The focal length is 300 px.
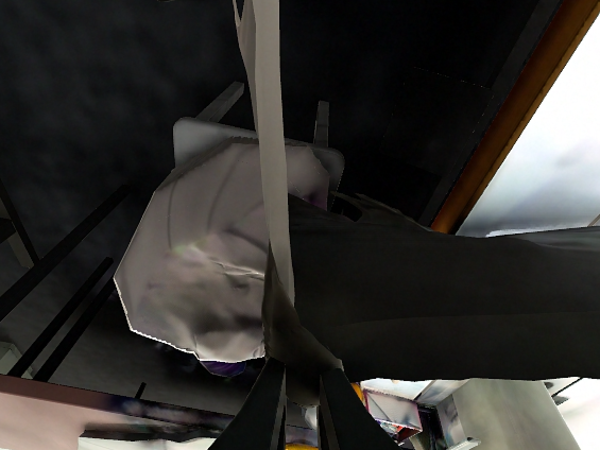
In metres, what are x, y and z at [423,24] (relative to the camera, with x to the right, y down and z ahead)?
(0.318, -0.516, 0.789)

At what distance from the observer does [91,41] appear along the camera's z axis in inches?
34.46

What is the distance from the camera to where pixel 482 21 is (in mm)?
775

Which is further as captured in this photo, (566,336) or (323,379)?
(566,336)

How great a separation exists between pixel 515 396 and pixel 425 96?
2.356 ft

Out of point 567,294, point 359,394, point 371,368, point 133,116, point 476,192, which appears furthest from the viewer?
point 133,116

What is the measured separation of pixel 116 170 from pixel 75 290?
88.8 centimetres

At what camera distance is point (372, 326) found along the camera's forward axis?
12.0cm

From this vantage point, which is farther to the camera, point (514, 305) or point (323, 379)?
point (514, 305)

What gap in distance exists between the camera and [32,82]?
37.77 inches

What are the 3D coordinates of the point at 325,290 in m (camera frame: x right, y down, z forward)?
(0.011, 0.029, 0.135)

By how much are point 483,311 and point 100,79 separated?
1.170m

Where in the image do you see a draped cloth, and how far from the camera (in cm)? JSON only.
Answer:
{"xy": [213, 176], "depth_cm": 51.7}

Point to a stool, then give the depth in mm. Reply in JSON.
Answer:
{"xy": [192, 142], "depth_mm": 587}

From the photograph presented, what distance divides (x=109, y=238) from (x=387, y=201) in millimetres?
1201

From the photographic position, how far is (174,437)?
1.956 feet

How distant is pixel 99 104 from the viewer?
98.5cm

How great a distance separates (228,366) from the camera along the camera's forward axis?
2.606ft

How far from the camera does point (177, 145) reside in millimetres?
594
